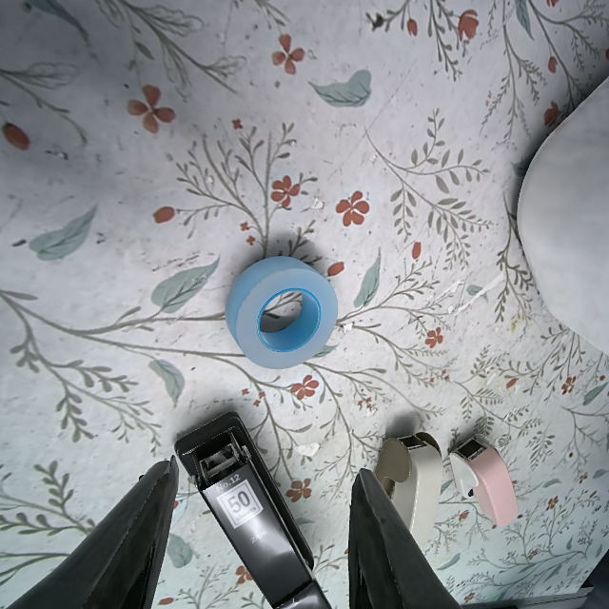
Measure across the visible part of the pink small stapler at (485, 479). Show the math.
Real size ≈ 6.5 cm
Opposite edges: (460, 446), (514, 517)
Apparent size = √((514 - 460)² + (517 - 446)²) = 89 px
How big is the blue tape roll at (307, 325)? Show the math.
Real size ≈ 4.7 cm
Opposite edges: (236, 341), (328, 280)
Apparent size = √((328 - 236)² + (341 - 280)²) = 110 px
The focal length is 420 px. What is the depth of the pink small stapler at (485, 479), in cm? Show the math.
Distance = focal length · real size / apparent size = 420 · 6.5 / 89 = 30.7 cm
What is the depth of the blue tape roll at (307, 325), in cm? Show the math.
Distance = focal length · real size / apparent size = 420 · 4.7 / 110 = 17.9 cm
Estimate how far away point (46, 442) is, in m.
0.172
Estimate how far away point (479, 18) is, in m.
0.186
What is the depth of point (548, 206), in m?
0.207
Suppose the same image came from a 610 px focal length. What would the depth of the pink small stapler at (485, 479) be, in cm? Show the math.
Distance = focal length · real size / apparent size = 610 · 6.5 / 89 = 44.6 cm
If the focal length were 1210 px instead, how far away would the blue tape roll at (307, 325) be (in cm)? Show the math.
Distance = focal length · real size / apparent size = 1210 · 4.7 / 110 = 51.7 cm
